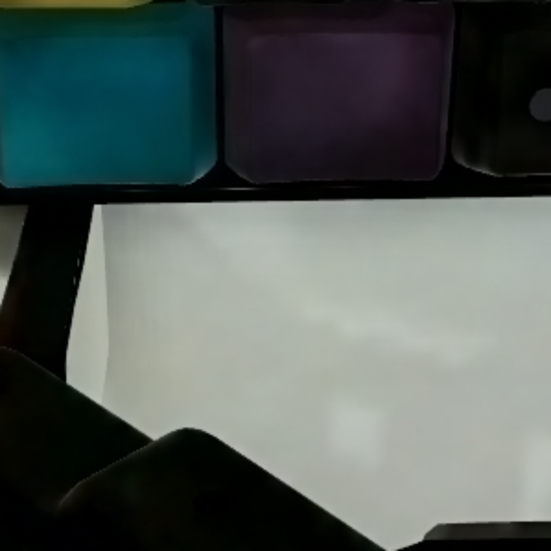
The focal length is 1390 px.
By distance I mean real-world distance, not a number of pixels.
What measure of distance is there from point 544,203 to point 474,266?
0.038 ft

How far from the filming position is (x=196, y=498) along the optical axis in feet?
0.306

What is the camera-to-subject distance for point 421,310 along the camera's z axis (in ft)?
0.574

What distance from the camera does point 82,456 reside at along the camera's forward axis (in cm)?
10.4

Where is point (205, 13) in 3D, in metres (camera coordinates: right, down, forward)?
(-0.007, -0.025, 0.134)

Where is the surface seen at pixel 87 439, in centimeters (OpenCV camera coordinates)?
(-1.4, 1.2, 10.6)

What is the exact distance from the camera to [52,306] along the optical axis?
13.0 centimetres

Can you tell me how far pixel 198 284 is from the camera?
0.565 feet

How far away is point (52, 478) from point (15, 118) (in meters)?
0.043

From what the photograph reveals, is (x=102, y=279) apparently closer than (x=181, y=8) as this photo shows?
No

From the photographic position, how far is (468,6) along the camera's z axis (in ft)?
0.446

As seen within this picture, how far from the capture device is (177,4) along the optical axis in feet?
0.444

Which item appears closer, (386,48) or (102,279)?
(386,48)

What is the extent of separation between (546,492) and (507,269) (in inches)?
1.36

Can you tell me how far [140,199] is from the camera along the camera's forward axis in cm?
14.7

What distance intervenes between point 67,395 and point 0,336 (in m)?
0.017

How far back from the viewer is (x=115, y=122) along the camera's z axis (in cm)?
13.3

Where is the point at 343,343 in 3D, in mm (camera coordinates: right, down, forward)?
(9, 9, 177)

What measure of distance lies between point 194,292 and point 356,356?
2.3 centimetres
